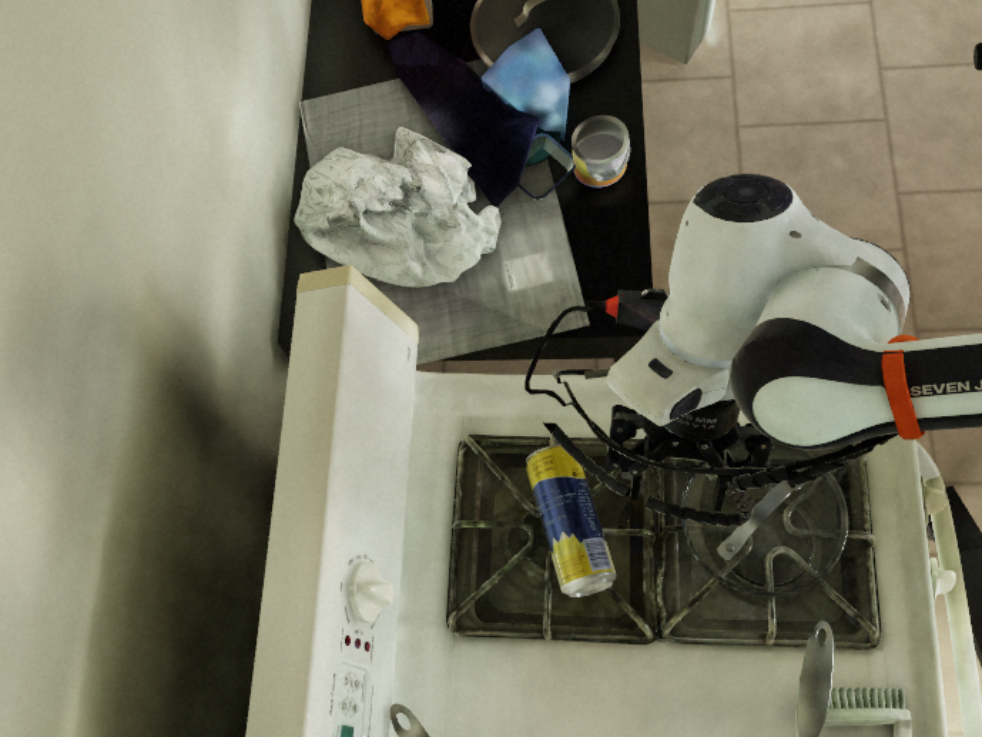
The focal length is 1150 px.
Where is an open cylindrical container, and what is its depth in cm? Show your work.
Pixel: (606, 144)
Edges: (601, 115), (601, 186)
Size in pixels = 186 - 115 = 71 px
Actual size ~ 9.5 cm
Depth = focal length * actual size / size in pixels = 1150 * 9.5 / 71 = 153.9 cm
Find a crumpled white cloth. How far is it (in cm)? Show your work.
Pixel: (402, 197)
Edges: (368, 276), (434, 142)
Size in pixels = sqrt((434 - 368)**2 + (276 - 142)**2) = 149 px
Actual size ~ 20.5 cm
Depth = focal length * actual size / size in pixels = 1150 * 20.5 / 149 = 158.2 cm
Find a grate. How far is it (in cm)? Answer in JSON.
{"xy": [803, 643], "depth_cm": 115.2}
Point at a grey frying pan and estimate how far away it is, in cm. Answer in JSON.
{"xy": [815, 694], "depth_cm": 102.9}
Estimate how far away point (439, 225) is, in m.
1.540
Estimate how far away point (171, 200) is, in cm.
121.7
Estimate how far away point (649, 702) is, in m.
1.154
